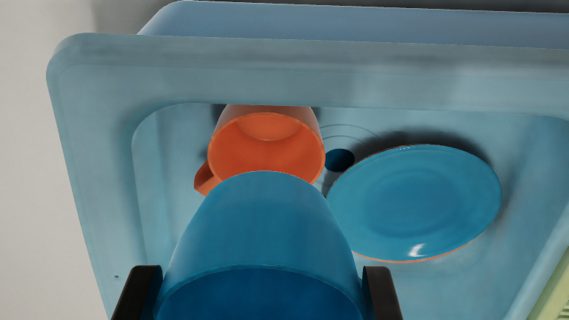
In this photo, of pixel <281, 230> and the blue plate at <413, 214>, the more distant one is the blue plate at <413, 214>.
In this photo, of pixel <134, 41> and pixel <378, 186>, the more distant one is pixel <378, 186>.
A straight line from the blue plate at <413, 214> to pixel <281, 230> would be 215 millimeters long.
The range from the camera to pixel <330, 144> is 321 millimeters.
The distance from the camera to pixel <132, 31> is 315 millimeters.
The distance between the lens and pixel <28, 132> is 362 millimeters.
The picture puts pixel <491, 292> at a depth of 345 millimeters.
